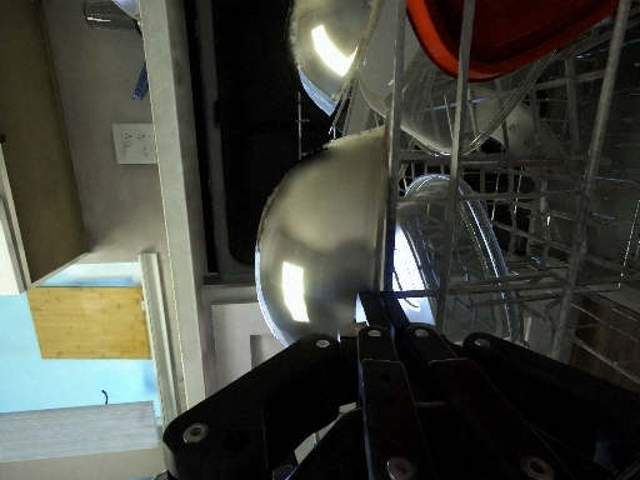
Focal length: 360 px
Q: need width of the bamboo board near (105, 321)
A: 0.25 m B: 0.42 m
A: B
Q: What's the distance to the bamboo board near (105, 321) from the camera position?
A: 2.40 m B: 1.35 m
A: B
